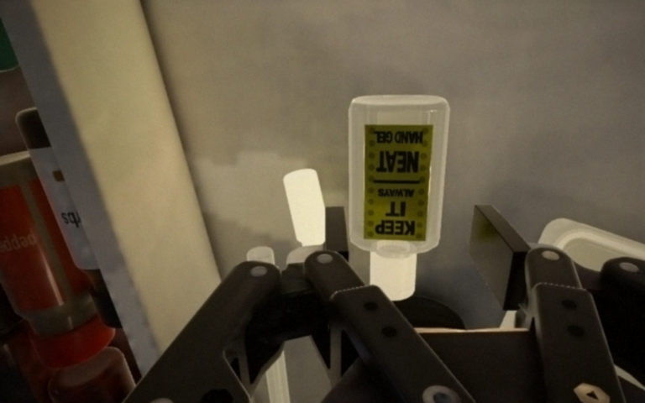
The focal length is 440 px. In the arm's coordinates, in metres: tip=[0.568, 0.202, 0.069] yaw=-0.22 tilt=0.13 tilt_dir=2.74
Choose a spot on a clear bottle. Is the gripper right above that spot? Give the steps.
Clear bottle: pixel (402, 196)
Spot straight below the gripper: (403, 204)
Gap right in the picture ≈ 0.000 m
Gap up in the picture ≈ 0.004 m
Picture right, in the arm's axes = (cos(yaw), sin(yaw)) = (cos(-0.22), sin(-0.22)) = (0.976, -0.218)
Picture up, in the arm's axes = (-sin(yaw), cos(yaw)) = (0.218, 0.976)
Move = gap right * picture right + gap up * picture up = 0.000 * (0.976, -0.218) + 0.004 * (0.218, 0.976) = (0.001, 0.004) m
New position = tip + move = (0.568, 0.202) + (0.001, 0.004) = (0.569, 0.206) m
Distance to move = sqrt(0.001^2 + 0.004^2) = 0.004 m
Lined up (within 0.02 m)? 0.004 < 0.02, so yes
